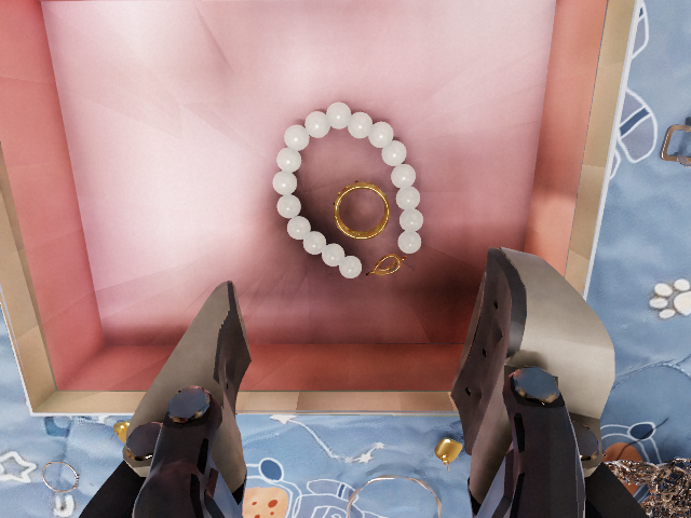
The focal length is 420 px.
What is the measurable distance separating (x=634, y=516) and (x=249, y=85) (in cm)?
17.3

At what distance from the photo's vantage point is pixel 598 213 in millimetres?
130

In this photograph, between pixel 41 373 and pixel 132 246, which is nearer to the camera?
pixel 41 373

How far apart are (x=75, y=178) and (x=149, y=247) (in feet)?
0.136

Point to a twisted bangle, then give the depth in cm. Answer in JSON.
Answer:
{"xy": [351, 499], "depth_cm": 23.2}

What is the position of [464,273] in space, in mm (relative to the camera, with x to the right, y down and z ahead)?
(54, 7, 190)

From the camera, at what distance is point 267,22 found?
6.27 inches

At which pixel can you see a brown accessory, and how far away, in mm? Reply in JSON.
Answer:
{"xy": [686, 163], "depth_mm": 168}

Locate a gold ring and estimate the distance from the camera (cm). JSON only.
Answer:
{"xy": [353, 234], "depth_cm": 17.3}

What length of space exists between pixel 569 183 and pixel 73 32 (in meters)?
0.195

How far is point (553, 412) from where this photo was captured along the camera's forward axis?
0.228 feet

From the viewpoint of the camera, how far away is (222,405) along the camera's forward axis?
8.9 centimetres

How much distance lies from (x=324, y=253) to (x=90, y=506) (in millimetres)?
118

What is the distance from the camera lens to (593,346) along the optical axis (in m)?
0.078

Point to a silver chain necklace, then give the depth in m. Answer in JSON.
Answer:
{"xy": [683, 472], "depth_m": 0.219}

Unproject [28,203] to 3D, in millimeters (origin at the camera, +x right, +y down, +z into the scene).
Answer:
(-116, -20, 153)

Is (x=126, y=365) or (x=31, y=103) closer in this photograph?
(x=31, y=103)

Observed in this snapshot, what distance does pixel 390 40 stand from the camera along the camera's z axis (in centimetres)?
16.1

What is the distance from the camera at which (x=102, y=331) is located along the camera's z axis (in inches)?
7.83

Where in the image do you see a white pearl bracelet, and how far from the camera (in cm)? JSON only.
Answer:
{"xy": [292, 207], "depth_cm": 17.1}

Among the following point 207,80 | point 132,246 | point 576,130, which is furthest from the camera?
point 132,246

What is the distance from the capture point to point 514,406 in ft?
0.242
